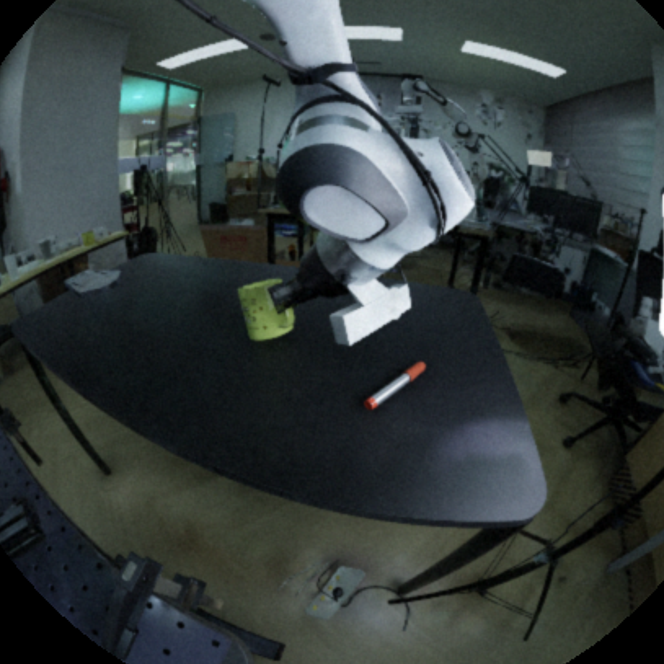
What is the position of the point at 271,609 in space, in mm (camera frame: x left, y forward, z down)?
(195, 590, 856)

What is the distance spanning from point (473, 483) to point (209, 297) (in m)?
0.69

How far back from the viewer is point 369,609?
601mm

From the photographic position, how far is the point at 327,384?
0.45 metres

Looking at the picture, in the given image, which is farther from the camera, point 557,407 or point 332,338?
point 557,407

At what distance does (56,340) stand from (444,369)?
2.837 feet

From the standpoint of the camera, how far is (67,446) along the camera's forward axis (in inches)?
36.72

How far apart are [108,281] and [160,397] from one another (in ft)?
2.00

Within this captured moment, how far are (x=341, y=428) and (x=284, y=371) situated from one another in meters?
0.15

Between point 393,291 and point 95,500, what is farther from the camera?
point 95,500

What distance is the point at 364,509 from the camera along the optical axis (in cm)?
27.5

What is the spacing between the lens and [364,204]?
0.20 m

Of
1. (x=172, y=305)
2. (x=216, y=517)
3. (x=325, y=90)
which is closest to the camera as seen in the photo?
(x=325, y=90)

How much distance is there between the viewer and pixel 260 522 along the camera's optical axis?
0.86 meters

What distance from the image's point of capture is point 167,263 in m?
0.93

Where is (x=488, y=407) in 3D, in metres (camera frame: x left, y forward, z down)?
(-0.244, 0.402, 0.124)

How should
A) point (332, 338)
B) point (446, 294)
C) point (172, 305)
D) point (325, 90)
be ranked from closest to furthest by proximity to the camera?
point (325, 90) < point (332, 338) < point (172, 305) < point (446, 294)

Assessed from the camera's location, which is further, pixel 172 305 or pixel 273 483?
pixel 172 305

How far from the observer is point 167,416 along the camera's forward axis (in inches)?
14.38

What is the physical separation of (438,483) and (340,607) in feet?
2.45

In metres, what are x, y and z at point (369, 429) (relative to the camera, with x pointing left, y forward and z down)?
(-0.049, 0.375, 0.133)

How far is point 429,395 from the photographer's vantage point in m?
0.43

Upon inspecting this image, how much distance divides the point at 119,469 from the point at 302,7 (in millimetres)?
1480
